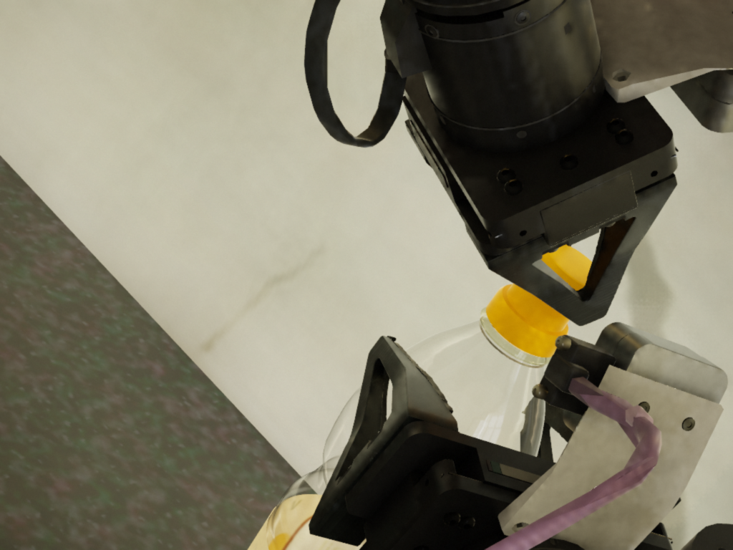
depth of pixel 328,483 = 57.3 centimeters
distance from camera to pixel 519,470 = 53.6 centimeters
distance from camera to pixel 556,23 = 46.5 centimeters
pixel 427,21 camera range = 46.5 centimeters
pixel 388,120 camera range = 51.0 centimeters
sensor-to-pixel 579,74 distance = 48.4 centimeters
pixel 427,21–pixel 579,74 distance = 5.3 centimeters
pixel 653,507 depth value = 53.2 centimeters
